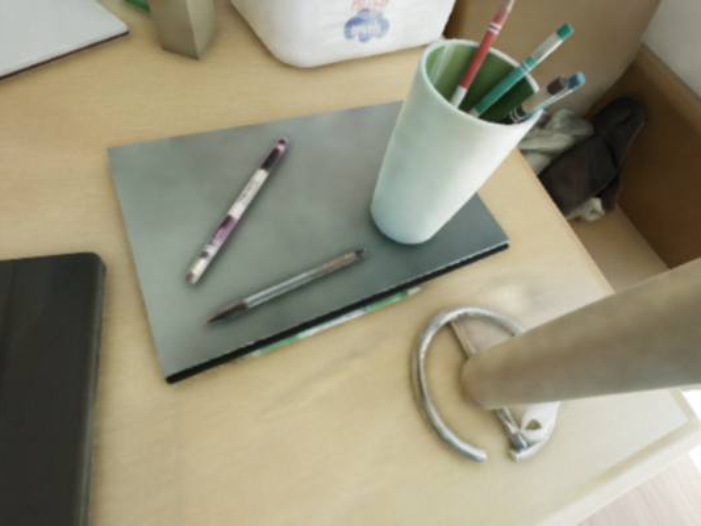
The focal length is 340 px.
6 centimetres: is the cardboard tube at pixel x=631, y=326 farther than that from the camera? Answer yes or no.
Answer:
yes
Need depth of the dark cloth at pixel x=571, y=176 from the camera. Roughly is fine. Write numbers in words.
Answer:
seventy-eight centimetres
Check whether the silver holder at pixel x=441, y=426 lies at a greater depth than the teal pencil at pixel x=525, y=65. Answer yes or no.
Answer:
yes
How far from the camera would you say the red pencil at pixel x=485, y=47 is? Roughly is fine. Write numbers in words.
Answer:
twenty-three centimetres
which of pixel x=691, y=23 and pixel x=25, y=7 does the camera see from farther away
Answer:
pixel x=691, y=23
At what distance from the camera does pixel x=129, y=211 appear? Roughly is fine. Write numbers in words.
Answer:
twenty-nine centimetres
